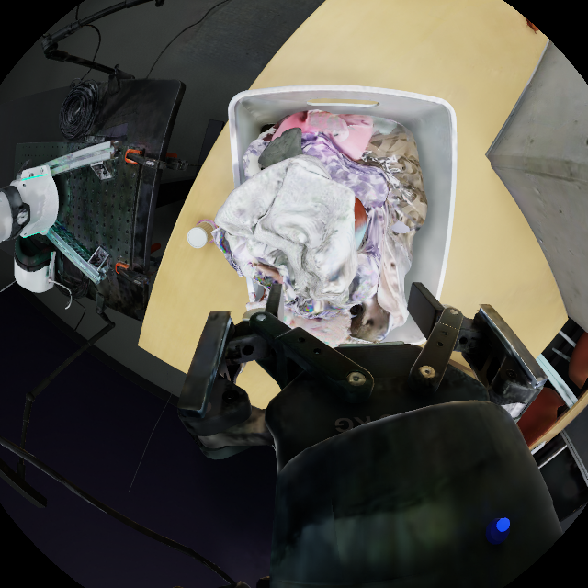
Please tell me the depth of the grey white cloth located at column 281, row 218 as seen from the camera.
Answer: 232mm, roughly.
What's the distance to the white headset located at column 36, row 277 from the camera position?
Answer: It's about 430mm away.
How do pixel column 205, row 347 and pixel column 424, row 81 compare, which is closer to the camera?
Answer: Closer: pixel column 205, row 347
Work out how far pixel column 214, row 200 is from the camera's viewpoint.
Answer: Roughly 443mm.
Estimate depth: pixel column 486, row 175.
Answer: About 382mm from the camera.
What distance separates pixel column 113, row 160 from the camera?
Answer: 384mm, roughly.
